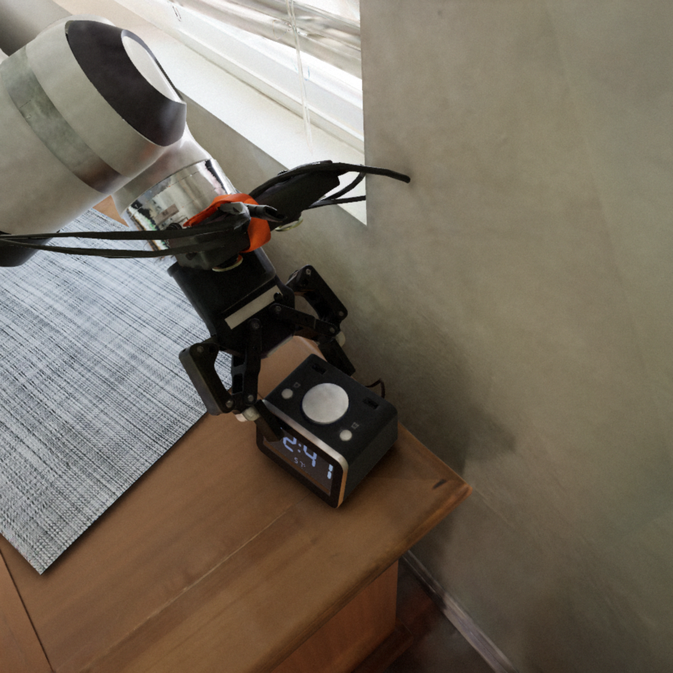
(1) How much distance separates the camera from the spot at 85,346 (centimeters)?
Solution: 63.3 centimetres.
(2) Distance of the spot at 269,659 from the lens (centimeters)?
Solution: 43.2 centimetres.
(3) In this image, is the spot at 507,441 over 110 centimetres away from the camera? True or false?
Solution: False.
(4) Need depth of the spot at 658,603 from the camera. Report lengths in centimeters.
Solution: 50.5 centimetres.
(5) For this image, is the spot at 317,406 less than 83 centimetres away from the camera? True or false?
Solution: True.
